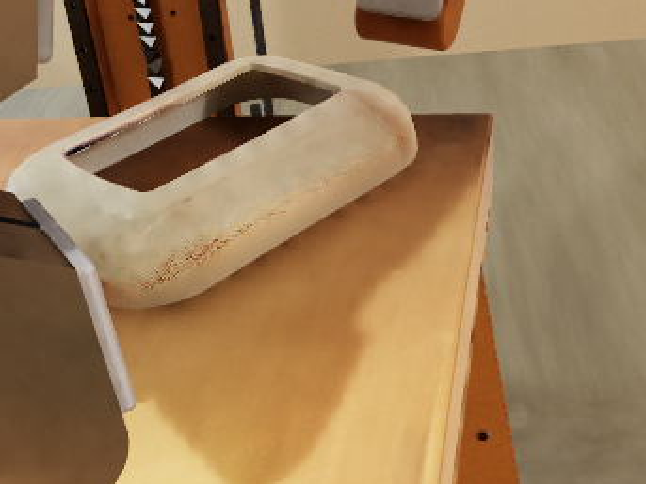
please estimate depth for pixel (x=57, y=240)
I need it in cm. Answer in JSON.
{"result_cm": 11.1}
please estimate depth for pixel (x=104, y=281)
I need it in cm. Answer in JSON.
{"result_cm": 20.3}
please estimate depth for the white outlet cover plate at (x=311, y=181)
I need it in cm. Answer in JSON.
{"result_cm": 22.3}
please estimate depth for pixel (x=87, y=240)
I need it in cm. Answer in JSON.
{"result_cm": 20.4}
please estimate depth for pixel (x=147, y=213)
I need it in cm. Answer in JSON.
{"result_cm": 20.3}
